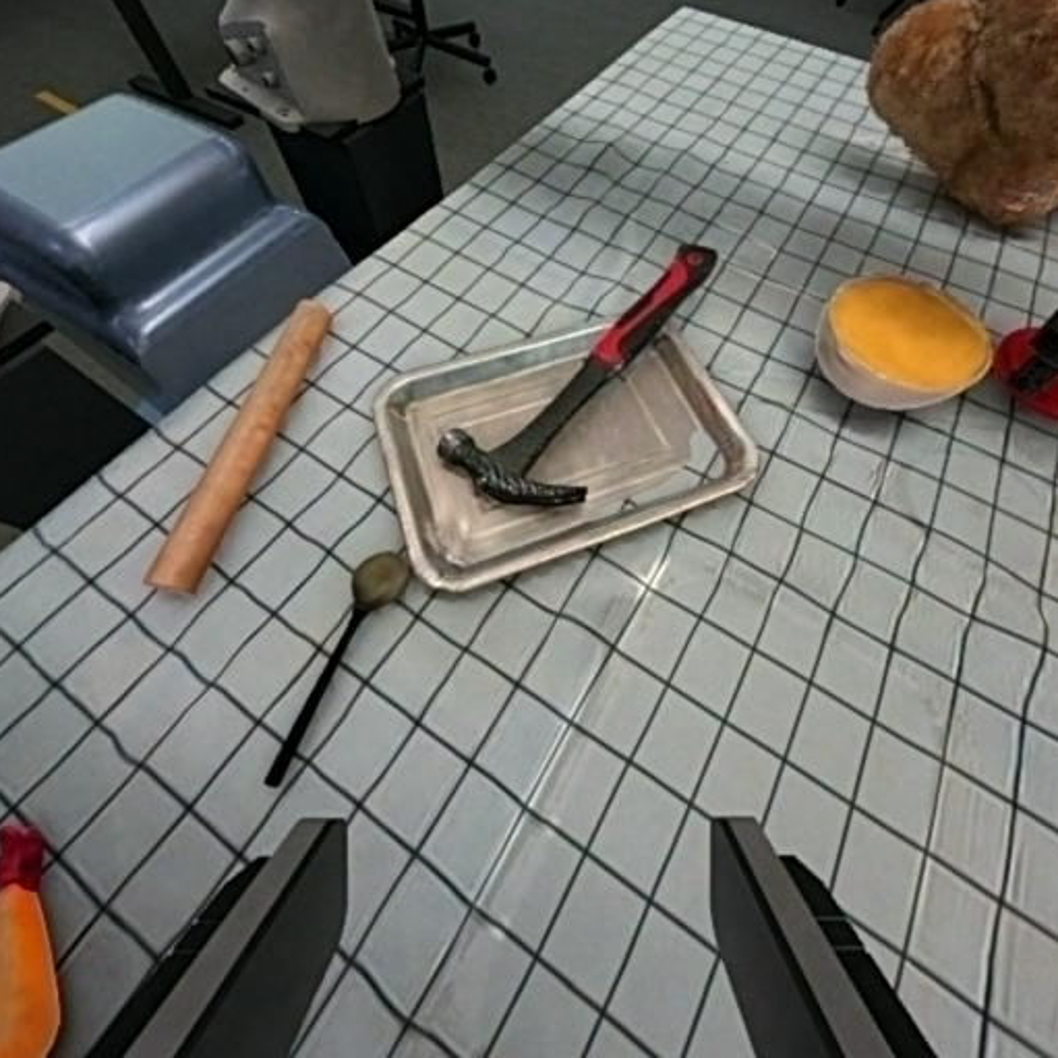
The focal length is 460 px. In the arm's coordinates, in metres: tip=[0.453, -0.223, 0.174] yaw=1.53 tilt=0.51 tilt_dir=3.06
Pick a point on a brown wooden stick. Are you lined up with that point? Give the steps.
Brown wooden stick: pixel (181, 545)
Spot straight below the gripper: (538, 766)
Gap right in the picture ≈ -0.221 m
Gap up in the picture ≈ 0.117 m
Picture right, in the arm's axes = (cos(yaw), sin(yaw)) = (cos(1.53), sin(1.53)) = (0.041, 0.999)
Picture up, in the arm's axes = (-sin(yaw), cos(yaw)) = (-0.999, 0.041)
Move = gap right * picture right + gap up * picture up = -0.221 * (0.041, 0.999) + 0.117 * (-0.999, 0.041) = (-0.126, -0.216) m
Goal = tip + move = (0.453, -0.223) + (-0.126, -0.216) = (0.327, -0.439) m
Length of the move = sqrt((-0.126)^2 + (-0.216)^2) = 0.250 m
Lined up (within 0.02 m)? 0.250 >= 0.02, so no
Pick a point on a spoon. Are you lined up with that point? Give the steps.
Spoon: pixel (377, 570)
Spot straight below the gripper: (538, 766)
Gap right in the picture ≈ -0.101 m
Gap up in the picture ≈ 0.105 m
Picture right, in the arm's axes = (cos(yaw), sin(yaw)) = (cos(1.53), sin(1.53)) = (0.041, 0.999)
Picture up, in the arm's axes = (-sin(yaw), cos(yaw)) = (-0.999, 0.041)
Move = gap right * picture right + gap up * picture up = -0.101 * (0.041, 0.999) + 0.105 * (-0.999, 0.041) = (-0.109, -0.097) m
Goal = tip + move = (0.453, -0.223) + (-0.109, -0.097) = (0.344, -0.320) m
Length of the move = sqrt((-0.109)^2 + (-0.097)^2) = 0.146 m
Lined up (within 0.02 m)? 0.146 >= 0.02, so no
